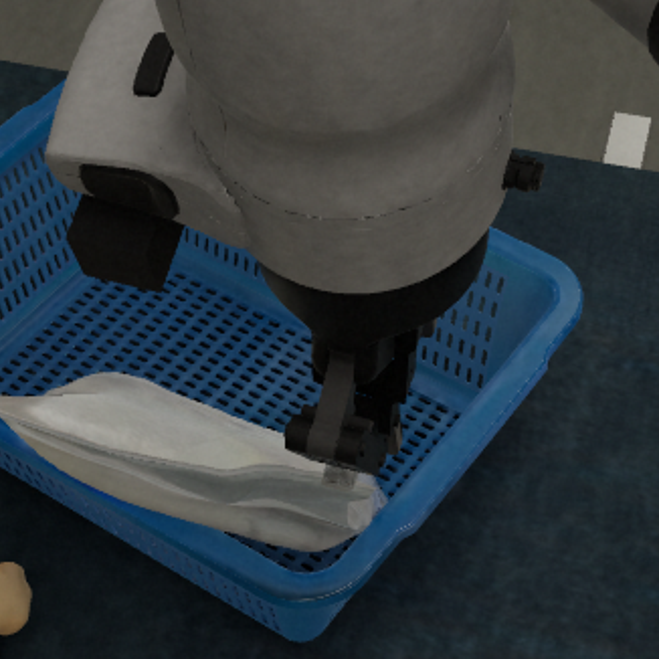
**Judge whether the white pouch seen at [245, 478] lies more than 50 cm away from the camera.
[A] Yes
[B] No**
A

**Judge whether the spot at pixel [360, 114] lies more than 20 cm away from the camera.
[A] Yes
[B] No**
A

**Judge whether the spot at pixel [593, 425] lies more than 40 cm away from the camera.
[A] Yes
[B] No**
A

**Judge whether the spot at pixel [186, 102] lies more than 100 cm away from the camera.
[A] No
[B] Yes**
A

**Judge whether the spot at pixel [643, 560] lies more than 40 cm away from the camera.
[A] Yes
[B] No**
A

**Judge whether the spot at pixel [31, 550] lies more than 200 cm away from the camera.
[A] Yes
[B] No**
B

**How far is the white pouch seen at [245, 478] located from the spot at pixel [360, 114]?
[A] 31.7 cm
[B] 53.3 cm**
A

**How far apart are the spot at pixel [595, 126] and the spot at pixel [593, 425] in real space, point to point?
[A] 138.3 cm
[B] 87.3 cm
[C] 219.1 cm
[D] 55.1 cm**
A

